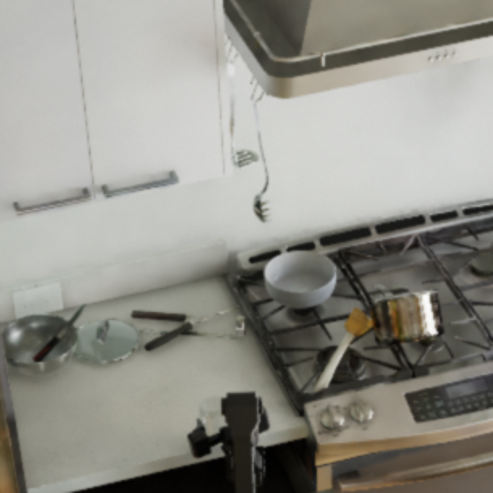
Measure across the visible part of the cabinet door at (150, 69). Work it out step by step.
Actual size ≈ 30.1 cm
Opposite edges: (80, 77), (216, 62)
Apparent size = √((216 - 80)² + (77 - 62)²) = 137 px
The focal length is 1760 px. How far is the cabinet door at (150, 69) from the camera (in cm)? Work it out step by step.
Distance = focal length · actual size / apparent size = 1760 · 30.1 / 137 = 386.7 cm
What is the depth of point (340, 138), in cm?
439.5
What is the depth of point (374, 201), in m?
4.53
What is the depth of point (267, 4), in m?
3.94
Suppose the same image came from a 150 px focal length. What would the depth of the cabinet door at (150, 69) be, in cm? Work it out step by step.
Distance = focal length · actual size / apparent size = 150 · 30.1 / 137 = 33.0 cm
